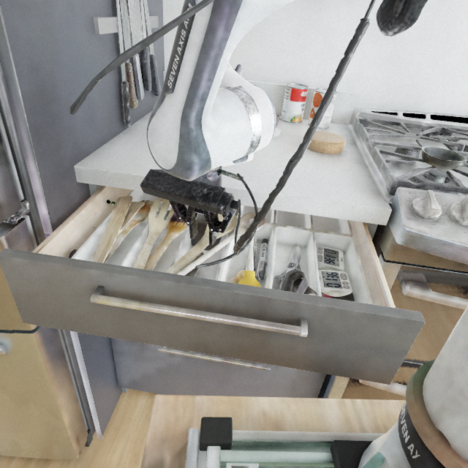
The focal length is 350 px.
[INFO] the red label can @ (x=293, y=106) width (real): 7 cm
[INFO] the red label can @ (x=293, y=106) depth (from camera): 115 cm
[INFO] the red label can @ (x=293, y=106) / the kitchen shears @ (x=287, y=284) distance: 72 cm
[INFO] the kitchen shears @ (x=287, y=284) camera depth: 66 cm
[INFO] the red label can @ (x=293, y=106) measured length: 13 cm
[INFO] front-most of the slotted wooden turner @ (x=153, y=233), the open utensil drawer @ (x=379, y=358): The open utensil drawer
